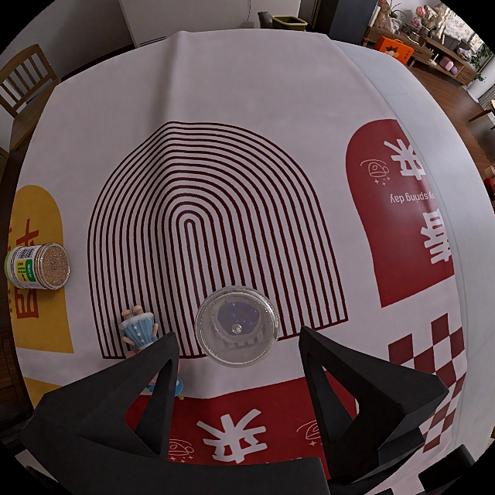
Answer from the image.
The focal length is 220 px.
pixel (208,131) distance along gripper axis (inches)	5.1
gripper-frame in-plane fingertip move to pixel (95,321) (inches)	5.0 to the left, then 1.2 down
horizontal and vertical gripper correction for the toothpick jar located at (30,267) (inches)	6.9 to the left, then 1.1 up
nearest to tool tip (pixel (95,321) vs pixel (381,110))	pixel (95,321)
